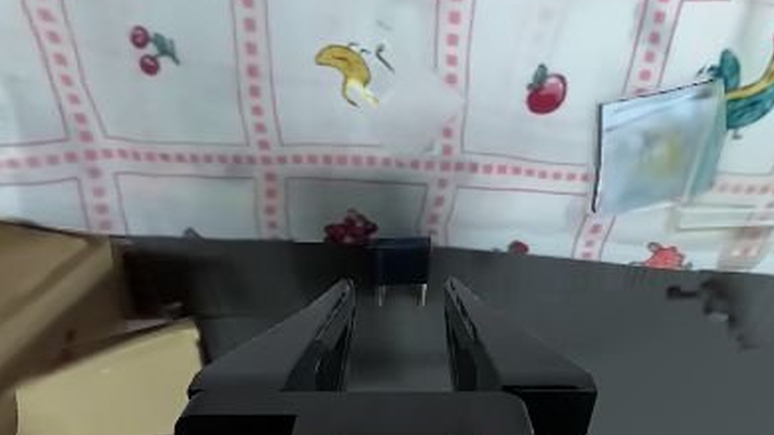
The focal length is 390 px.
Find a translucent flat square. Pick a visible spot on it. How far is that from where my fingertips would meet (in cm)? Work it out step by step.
Where the fingertips would meet: pixel (400, 299), depth ~ 16.1 cm
Translucent flat square: pixel (645, 134), depth ~ 15.3 cm
Ahead = object depth - fingertip depth = 15.3 - 16.1 = -0.8 cm
Right of the fingertips ~ 9.7 cm
Down from the fingertips ~ -6.6 cm
Straight-line distance = sqrt(ahead**2 + right**2 + down**2) = sqrt((-0.8)**2 + 9.7**2 + (-6.6)**2) = 11.8 cm
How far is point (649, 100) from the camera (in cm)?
14.9
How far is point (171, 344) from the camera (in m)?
0.149
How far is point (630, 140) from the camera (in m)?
0.154
